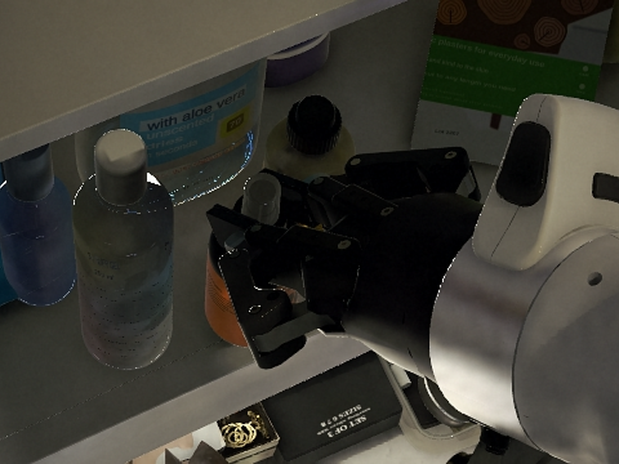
range to the tall bottle near (115,293) (centimeters): 81.9
range to the blue-purple bottle near (19,233) (centimeters): 84.3
range to pixel (381,438) (centimeters): 147.3
range to pixel (47,18) (centimeters): 69.8
range to pixel (584,299) (centimeters): 61.0
range to pixel (526,241) (centimeters): 63.3
pixel (381,438) to the tall bottle near (115,293) dist (centimeters): 68.7
pixel (348,450) depth value (centimeters): 146.5
